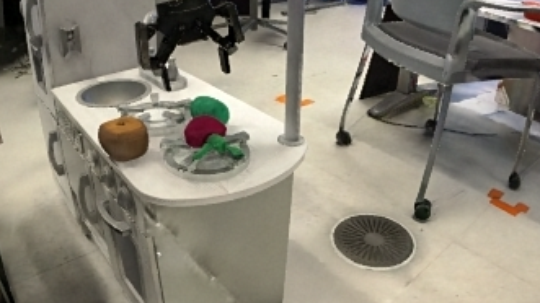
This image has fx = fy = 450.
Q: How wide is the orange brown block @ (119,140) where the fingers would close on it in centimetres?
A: ~7.6 centimeters.
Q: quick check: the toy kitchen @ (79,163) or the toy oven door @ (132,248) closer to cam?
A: The toy oven door.
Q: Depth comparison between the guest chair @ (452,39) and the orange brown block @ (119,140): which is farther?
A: The guest chair.
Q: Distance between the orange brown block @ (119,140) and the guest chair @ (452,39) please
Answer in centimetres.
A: ~88.0 centimeters.
